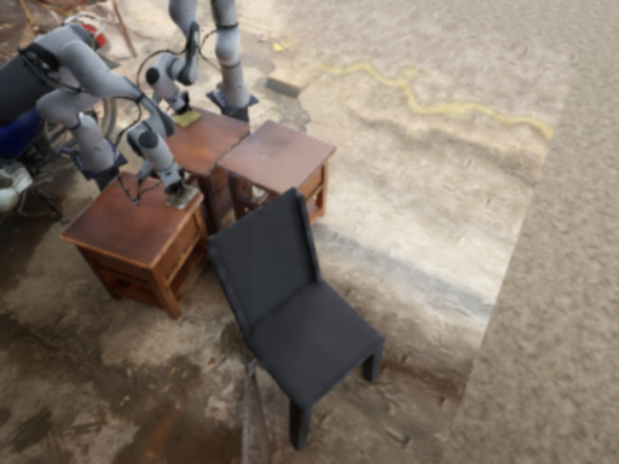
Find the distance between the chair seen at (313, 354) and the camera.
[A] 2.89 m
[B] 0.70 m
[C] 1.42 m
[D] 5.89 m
[C] 1.42 m
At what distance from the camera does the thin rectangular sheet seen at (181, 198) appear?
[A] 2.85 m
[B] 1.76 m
[B] 1.76 m
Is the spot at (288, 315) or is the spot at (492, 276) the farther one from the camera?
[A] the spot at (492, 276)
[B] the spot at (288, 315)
[A] the spot at (492, 276)
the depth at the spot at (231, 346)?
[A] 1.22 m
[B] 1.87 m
[B] 1.87 m
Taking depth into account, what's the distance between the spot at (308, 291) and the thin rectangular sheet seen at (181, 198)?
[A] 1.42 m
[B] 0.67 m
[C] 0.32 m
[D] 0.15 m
[B] 0.67 m
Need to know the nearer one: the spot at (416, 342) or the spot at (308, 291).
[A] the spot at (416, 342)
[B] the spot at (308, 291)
[B] the spot at (308, 291)
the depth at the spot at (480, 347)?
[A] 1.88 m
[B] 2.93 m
[A] 1.88 m
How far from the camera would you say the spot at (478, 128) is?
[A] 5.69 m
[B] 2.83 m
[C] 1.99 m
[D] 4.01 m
[B] 2.83 m
